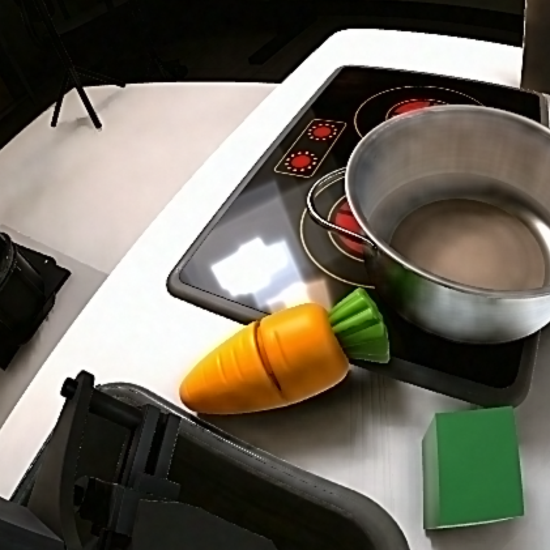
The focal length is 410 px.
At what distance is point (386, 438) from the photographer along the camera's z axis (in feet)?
0.50

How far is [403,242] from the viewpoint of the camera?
205 millimetres

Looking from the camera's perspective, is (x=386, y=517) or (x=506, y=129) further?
(x=506, y=129)

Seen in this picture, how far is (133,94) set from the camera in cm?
71.8

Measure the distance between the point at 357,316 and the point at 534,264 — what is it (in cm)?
10.9

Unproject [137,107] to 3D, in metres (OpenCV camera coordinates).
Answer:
(-0.252, -0.303, 0.671)

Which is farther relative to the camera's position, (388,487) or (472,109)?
(472,109)

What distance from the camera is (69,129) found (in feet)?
2.28

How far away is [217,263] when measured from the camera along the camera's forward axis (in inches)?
8.84

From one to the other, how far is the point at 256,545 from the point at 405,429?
0.09 meters

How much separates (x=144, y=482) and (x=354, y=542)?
4.43 inches

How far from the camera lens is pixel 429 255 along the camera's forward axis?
7.73 inches

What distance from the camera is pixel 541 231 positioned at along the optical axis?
0.19 meters

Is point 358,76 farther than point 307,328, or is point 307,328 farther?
point 358,76

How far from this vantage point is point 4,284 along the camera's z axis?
34.3 cm

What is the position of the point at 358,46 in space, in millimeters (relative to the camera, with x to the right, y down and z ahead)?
(88, -243, 379)

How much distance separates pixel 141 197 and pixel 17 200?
27.5 centimetres

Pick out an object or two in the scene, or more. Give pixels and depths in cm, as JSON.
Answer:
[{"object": "carrot", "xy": [212, 380], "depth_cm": 15.4}, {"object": "silver pot", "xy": [489, 212], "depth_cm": 20.5}, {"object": "green block", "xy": [477, 484], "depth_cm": 10.0}]
